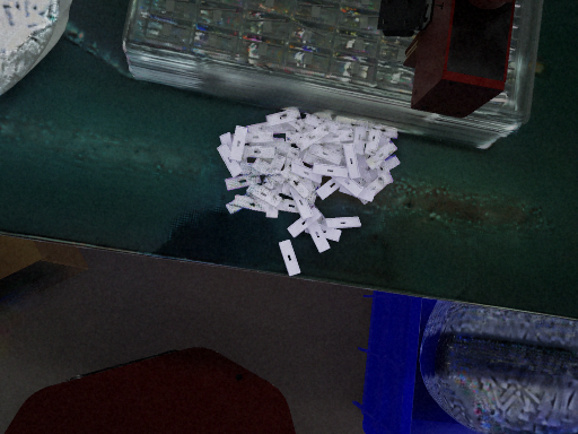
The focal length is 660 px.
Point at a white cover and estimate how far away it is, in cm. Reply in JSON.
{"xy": [317, 167], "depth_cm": 68.4}
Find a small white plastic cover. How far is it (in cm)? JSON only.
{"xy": [303, 192], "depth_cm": 67.6}
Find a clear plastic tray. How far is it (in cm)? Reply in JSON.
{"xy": [285, 67], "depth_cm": 60.0}
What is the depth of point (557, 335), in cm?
121.0
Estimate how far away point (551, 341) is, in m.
1.210
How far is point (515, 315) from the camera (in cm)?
122.7
